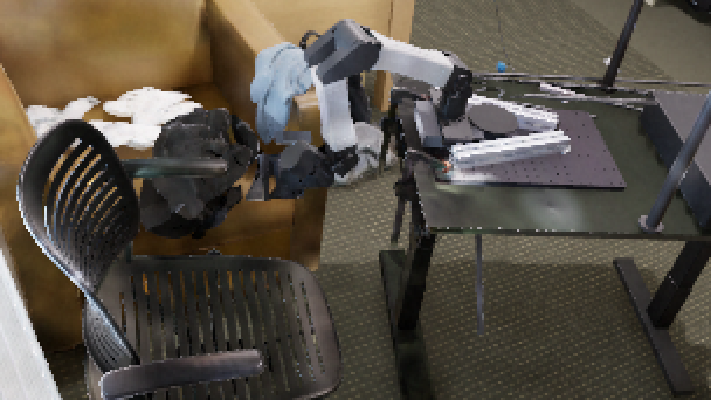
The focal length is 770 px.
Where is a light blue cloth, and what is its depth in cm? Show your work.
Location: (270, 85)
Edges: (257, 114), (298, 47)
Apparent span = sqrt((298 - 257)^2 + (114 - 47)^2) = 79 px
Actual span ≈ 20.4 cm
Depth = focal length * actual span / apparent span = 770 * 20.4 / 79 = 198.8 cm
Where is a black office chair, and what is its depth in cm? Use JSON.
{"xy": [216, 359], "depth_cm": 125.6}
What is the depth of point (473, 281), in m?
2.54
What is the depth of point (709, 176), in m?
1.74
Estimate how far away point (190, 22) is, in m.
2.12
